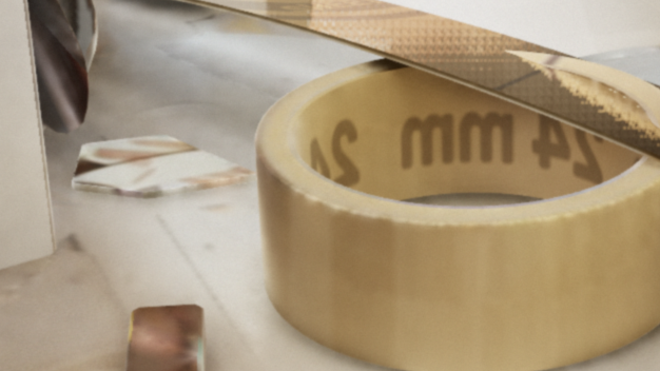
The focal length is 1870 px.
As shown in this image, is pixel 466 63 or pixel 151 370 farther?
pixel 466 63

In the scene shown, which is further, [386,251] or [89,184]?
[89,184]

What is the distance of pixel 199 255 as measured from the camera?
47.2 centimetres

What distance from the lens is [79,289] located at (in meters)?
0.458

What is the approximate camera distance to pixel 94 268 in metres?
0.468

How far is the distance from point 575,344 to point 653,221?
0.106ft

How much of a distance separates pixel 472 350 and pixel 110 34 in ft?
0.822

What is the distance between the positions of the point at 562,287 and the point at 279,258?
0.222 feet

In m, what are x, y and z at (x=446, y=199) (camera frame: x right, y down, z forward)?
(0.031, 0.004, 0.495)

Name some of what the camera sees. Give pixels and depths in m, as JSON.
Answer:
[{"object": "white scrap", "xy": [153, 169], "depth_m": 0.514}, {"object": "long gold strip", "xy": [563, 99], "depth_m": 0.449}]

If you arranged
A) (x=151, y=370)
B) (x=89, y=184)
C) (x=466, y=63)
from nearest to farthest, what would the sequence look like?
(x=151, y=370), (x=466, y=63), (x=89, y=184)

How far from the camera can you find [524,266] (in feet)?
1.315

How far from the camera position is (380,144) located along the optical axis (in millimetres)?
485

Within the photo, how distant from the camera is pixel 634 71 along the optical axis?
57.1 cm

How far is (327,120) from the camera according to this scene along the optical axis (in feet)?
1.537

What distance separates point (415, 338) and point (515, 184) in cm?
9.4

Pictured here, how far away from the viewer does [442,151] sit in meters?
0.491

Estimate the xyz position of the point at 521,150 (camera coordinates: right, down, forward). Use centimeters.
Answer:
(5.0, -0.9, 48.8)
